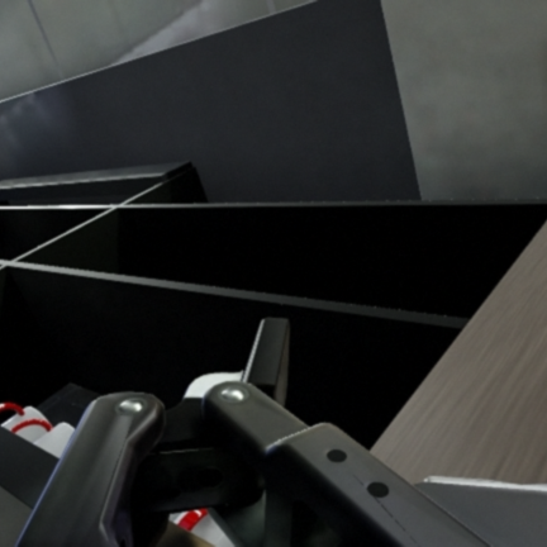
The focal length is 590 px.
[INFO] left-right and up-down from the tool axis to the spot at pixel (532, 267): right 16.2 cm / down 10.5 cm
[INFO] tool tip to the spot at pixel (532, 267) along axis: 38.8 cm
